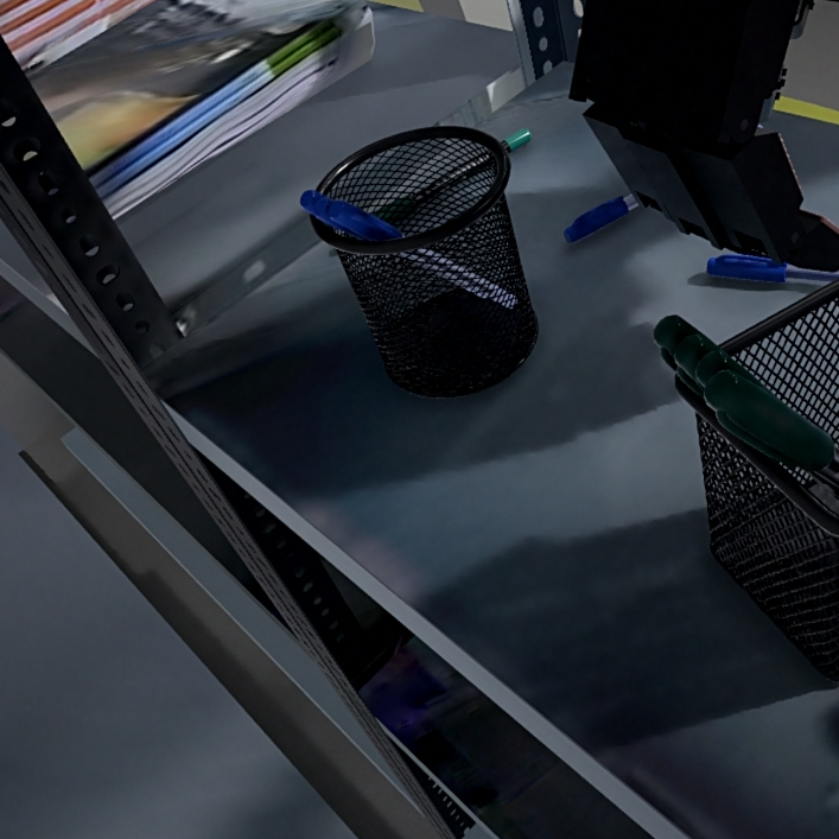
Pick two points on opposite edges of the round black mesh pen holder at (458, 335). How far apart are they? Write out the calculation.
Actual size ~ 13.1 cm
Opposite edges: (383, 138), (506, 379)
Size in the image = sqrt((506 - 383)**2 + (379 - 138)**2) = 271 px
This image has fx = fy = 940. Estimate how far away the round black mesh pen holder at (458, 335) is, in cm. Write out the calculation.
Depth = focal length * actual size / size in the image = 940 * 13.1 / 271 = 45.4 cm
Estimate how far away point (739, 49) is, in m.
0.314
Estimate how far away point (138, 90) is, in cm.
65.8
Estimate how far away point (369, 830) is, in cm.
164.1
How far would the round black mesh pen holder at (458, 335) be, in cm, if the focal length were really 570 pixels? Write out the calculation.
Depth = focal length * actual size / size in the image = 570 * 13.1 / 271 = 27.6 cm
